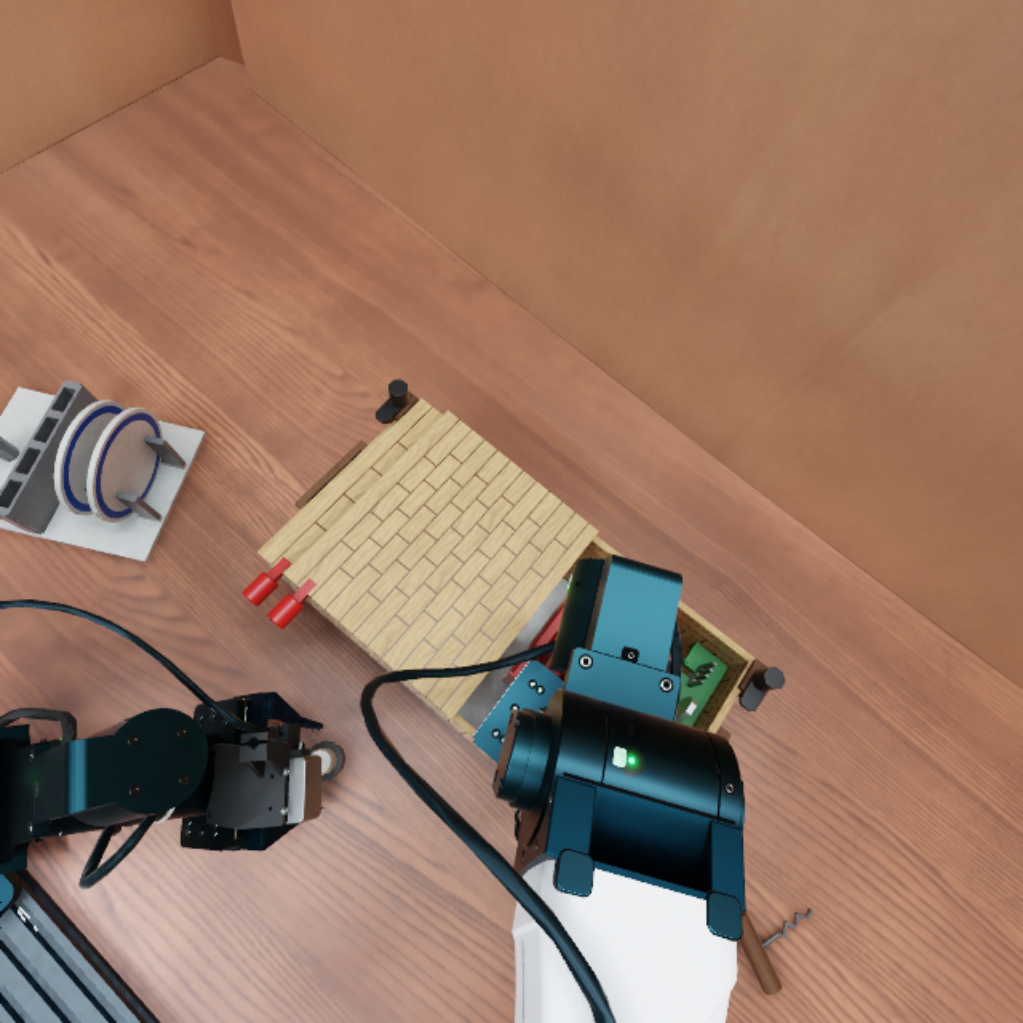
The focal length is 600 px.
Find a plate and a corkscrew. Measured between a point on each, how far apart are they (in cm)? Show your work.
Plate: at (117, 448), depth ≈ 52.8 cm
Corkscrew: at (756, 948), depth ≈ 51.4 cm
Difference in the image plane ≈ 70.8 cm
Depth difference = 52.8 - 51.4 = 1.4 cm
Total distance = √(difference in the image plane² + depth difference²) = √(70.8² + 1.4²) = 70.8 cm
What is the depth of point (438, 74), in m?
0.604
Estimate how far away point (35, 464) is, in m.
0.551
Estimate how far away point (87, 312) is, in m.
0.679
